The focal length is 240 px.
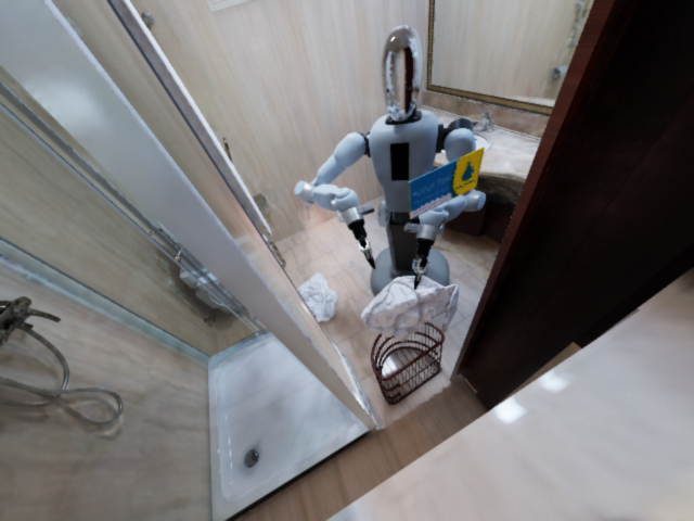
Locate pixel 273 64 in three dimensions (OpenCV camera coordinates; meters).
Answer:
(-0.522, -1.396, 1.692)

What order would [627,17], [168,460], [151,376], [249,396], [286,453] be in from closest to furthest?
[627,17], [168,460], [151,376], [286,453], [249,396]

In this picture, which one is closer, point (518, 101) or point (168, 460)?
point (168, 460)

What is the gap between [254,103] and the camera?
1784 mm

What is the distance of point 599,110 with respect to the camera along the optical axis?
38.3 cm

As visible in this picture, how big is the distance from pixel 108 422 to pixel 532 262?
1532mm

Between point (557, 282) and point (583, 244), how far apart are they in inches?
5.20

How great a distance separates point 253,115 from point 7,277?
1608 mm

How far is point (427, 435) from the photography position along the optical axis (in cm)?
129.2

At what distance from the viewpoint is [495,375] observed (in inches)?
41.69

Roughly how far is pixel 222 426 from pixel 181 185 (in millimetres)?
1749

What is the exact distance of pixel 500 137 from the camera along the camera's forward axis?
1682mm

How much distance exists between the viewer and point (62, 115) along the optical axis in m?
0.15

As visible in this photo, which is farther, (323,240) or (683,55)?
(323,240)

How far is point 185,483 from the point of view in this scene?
3.636 ft

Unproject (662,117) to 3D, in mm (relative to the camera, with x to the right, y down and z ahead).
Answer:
(438, -198, 330)

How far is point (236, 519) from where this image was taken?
1.23 m
